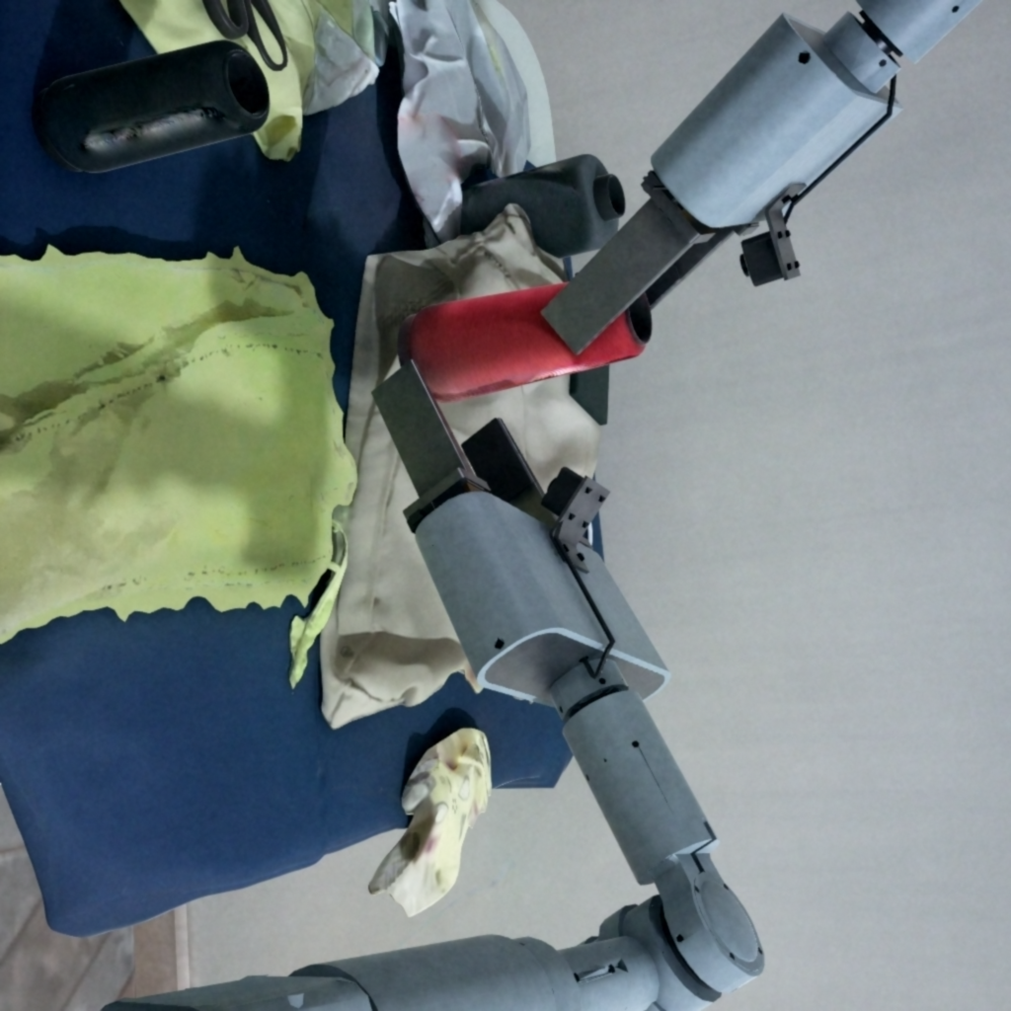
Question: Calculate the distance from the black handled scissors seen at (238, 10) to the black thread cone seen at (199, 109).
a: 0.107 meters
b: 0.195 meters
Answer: b

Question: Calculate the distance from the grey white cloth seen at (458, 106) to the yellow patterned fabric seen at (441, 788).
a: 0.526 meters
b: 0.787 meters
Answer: a

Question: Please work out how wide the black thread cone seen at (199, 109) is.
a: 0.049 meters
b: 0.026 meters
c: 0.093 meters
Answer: a

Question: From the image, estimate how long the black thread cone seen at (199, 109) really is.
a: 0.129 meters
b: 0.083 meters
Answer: a

